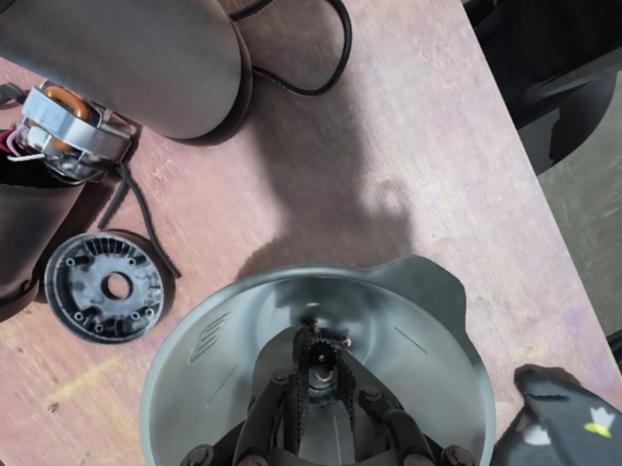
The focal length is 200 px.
The picture puts the bare electric motor @ x=101, y=139 at a depth of 0.152m.
From where the picture was taken, the black power cord @ x=256, y=8 is about 0.148m away.
When the small black gear @ x=331, y=354 and pixel x=557, y=306 are compared by distance to the camera, the closer is the small black gear @ x=331, y=354.
The depth of the black round base cover @ x=110, y=316 is 0.191m.
